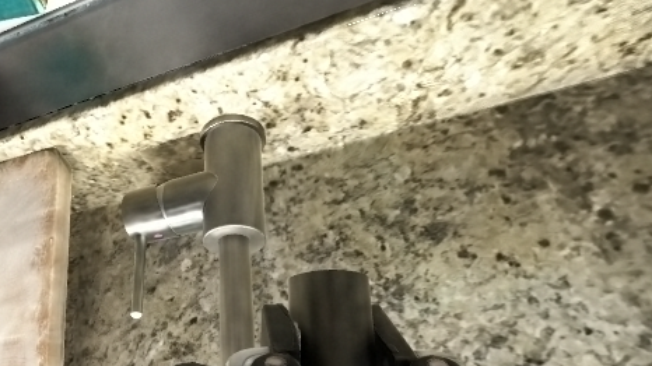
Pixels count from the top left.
- How far is pixel [183, 341] from where the picture was taken?
- About 38.7 centimetres
- How far would I have to move to get from pixel [427, 312] to pixel [535, 69] in a straight line?
- About 19.8 centimetres
- Say which is more distant from the camera: pixel [535, 69] or pixel [484, 295].
- Pixel [535, 69]
- Tell me how far into the scene pixel [42, 162] sits, measured from the camera.
- About 40.1 centimetres
- Along the viewing direction, how far away is pixel [73, 354]?
- About 40.0 centimetres
- Now find how far pixel [42, 162] is from pixel [183, 341].
- About 20.1 centimetres
- How far into the scene is pixel [427, 312], counting from the camera?
- About 36.6 centimetres
- What's the z-distance of pixel [396, 278] from the camera?
- About 38.4 centimetres
